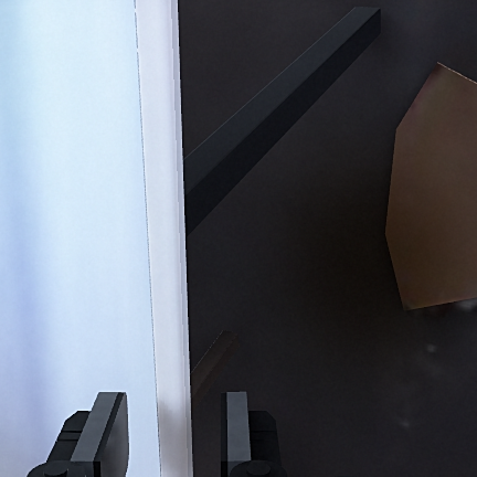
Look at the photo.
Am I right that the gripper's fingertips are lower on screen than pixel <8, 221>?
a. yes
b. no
a.
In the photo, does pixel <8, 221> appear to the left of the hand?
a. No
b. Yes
b.
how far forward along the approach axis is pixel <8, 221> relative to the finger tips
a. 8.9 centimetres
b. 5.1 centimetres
b.
